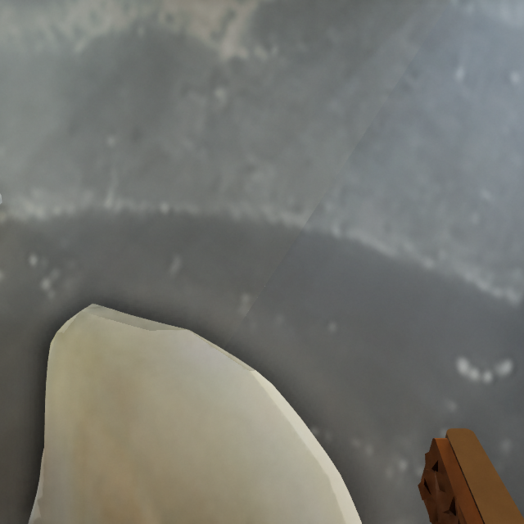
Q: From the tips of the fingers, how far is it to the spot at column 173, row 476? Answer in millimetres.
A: 21
